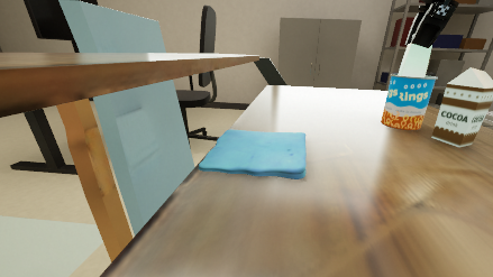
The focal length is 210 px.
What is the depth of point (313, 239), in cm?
13.6
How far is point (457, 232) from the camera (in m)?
0.146
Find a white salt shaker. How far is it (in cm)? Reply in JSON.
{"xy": [416, 57], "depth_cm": 32.5}
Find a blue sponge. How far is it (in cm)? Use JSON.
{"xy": [291, 146], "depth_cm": 24.5}
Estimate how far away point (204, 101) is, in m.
1.706
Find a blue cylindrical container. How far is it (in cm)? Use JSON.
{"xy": [396, 108], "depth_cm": 34.5}
